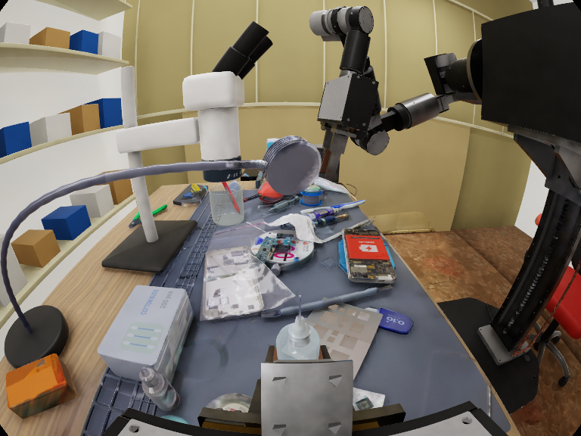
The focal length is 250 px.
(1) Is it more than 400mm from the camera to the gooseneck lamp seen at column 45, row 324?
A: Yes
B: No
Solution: B
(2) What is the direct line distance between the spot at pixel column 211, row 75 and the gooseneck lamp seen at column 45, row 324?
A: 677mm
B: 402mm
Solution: B
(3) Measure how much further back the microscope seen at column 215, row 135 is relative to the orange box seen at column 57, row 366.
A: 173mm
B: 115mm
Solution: A
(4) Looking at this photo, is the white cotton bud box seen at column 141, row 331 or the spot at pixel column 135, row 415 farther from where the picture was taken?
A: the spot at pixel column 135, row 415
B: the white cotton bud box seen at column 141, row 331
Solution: B
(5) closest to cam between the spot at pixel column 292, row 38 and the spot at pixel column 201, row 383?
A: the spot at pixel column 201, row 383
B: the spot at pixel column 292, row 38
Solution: A
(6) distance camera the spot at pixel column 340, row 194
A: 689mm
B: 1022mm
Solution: A
